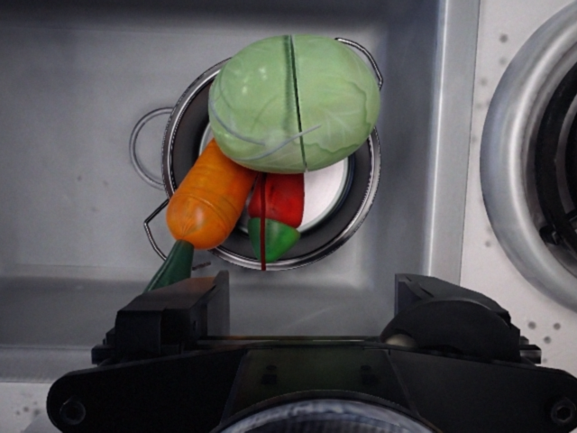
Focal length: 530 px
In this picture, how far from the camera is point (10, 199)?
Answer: Estimated at 281 mm.
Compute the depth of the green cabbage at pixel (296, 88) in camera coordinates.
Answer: Roughly 211 mm.
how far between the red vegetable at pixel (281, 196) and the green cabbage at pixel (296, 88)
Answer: ~50 mm
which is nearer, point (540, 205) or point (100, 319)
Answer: It looks like point (540, 205) is nearer.
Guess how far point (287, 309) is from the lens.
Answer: Estimated at 260 mm.
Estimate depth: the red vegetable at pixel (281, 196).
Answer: The depth is 239 mm.
